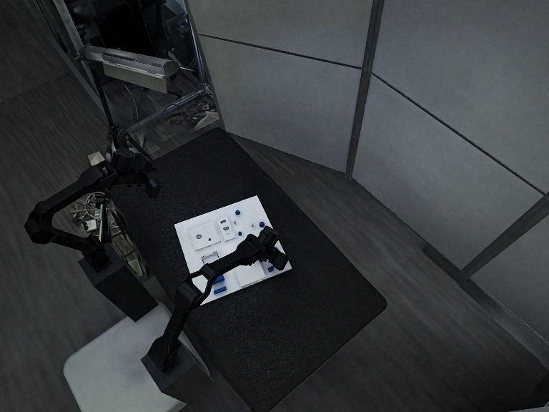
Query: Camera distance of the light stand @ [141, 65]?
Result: The camera sees the light stand @ [141, 65] at a depth of 1.0 m.
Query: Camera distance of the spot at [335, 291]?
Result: The camera sees the spot at [335, 291] at a depth of 1.5 m.
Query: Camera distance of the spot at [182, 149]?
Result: The camera sees the spot at [182, 149] at a depth of 1.9 m.
